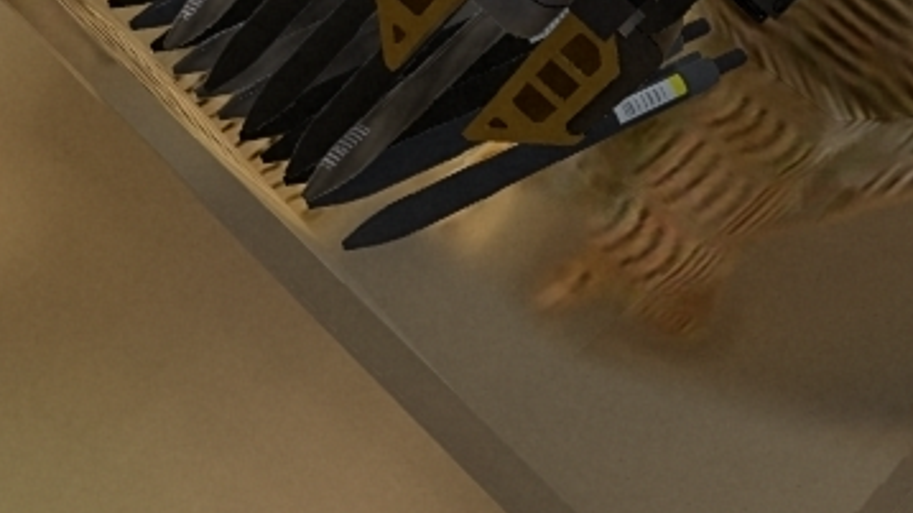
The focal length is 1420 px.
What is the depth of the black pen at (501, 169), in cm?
45.7
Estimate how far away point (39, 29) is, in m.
0.373
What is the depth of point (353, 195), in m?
0.429
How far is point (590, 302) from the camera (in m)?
0.416
